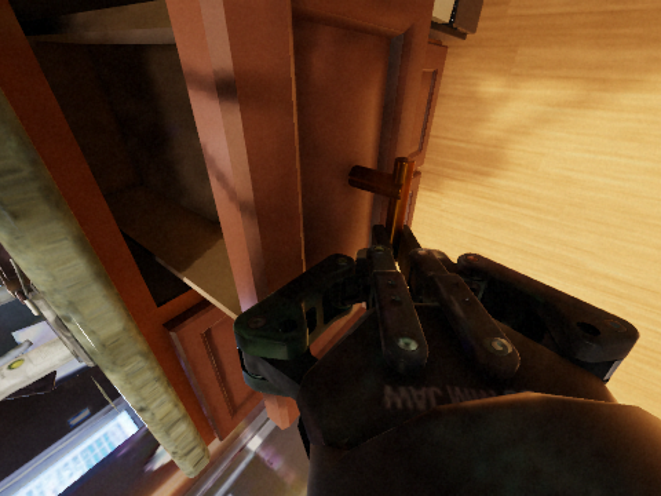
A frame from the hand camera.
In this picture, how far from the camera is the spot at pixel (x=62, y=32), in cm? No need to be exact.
roughly 21 cm
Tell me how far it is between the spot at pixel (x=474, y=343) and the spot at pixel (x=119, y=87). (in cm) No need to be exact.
roughly 53 cm
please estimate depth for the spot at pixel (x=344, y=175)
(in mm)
roughly 146 mm
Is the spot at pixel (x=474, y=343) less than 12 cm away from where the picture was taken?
yes
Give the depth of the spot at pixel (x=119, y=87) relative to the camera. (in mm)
roughly 398 mm
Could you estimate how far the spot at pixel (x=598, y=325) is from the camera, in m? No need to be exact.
roughly 0.08 m
